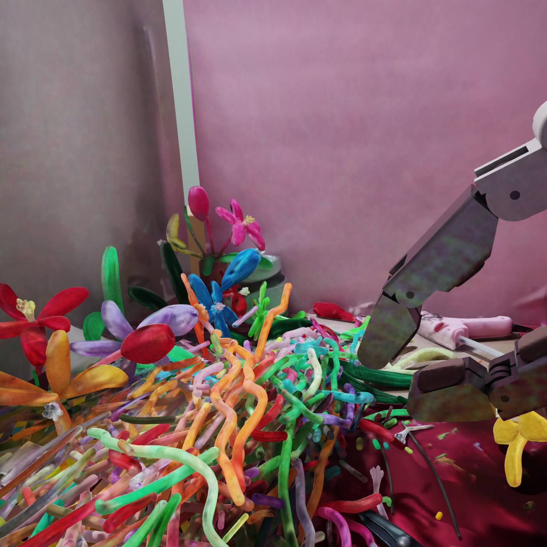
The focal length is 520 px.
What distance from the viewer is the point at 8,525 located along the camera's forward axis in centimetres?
26.2

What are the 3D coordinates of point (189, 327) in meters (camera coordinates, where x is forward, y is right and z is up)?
(0.477, -0.077, -0.050)

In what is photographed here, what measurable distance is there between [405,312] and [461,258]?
4.8cm

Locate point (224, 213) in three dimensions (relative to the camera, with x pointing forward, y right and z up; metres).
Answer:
(0.734, -0.069, 0.085)

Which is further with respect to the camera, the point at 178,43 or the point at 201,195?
the point at 178,43

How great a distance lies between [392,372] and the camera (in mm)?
567

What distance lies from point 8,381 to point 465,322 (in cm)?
53.7

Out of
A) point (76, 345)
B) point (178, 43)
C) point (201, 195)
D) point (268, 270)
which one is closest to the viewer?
point (76, 345)

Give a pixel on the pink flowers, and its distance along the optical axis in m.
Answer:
(249, 228), 0.747 m

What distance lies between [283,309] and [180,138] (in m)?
1.695

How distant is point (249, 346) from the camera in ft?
1.661

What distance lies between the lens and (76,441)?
0.373 metres

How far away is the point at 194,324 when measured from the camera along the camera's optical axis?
477 mm

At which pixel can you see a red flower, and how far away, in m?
[78,294], 0.422 m

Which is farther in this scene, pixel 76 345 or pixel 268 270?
pixel 268 270

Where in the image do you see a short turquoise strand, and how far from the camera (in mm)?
[352, 398], 367 mm

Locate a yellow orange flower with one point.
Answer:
(117, 378)

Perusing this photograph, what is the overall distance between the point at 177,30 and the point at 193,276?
1591 mm

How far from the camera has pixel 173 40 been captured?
6.304 ft

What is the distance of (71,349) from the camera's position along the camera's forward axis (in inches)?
16.97

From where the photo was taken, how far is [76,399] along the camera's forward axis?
0.550 metres
